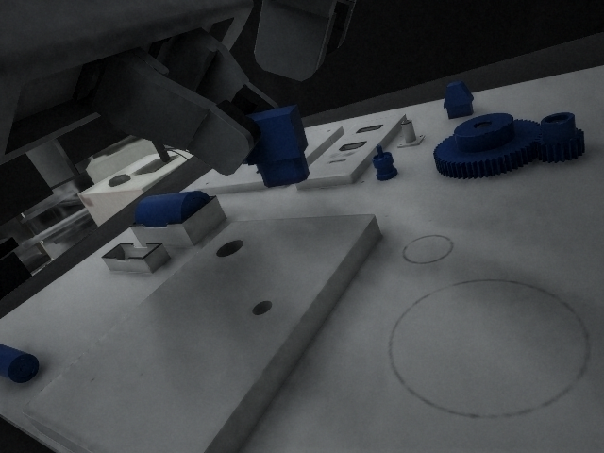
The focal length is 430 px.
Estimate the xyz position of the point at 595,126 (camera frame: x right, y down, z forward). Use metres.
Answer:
(0.169, -0.057, 0.246)

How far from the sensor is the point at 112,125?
168.7 cm

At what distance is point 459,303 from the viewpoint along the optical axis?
0.163m

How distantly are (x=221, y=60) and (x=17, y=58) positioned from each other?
3.57 inches

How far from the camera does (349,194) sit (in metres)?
0.287

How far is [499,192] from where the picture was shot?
221mm

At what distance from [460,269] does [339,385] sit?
0.236 ft

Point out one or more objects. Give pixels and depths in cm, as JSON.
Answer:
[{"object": "blue stepped knob", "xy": [385, 168], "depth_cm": 28.3}, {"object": "large blue cylinder", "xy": [165, 208], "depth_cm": 31.2}, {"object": "thin blue rod", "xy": [15, 362], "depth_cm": 22.2}, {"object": "blue block", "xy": [456, 91], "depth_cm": 33.0}, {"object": "blue round gear", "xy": [468, 160], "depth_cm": 24.4}]

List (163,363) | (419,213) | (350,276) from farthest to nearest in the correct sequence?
(419,213)
(350,276)
(163,363)

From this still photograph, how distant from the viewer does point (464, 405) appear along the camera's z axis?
0.126 meters

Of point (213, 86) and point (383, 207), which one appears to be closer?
point (213, 86)

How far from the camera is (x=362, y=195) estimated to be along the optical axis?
0.278 meters

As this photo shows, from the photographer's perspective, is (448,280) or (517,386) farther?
(448,280)

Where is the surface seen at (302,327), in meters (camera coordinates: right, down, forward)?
(0.000, 0.040, 0.167)

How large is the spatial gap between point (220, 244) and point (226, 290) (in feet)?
0.181

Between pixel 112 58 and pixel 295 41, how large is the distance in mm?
55

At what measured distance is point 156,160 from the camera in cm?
182.2

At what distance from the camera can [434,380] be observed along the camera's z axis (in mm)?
137
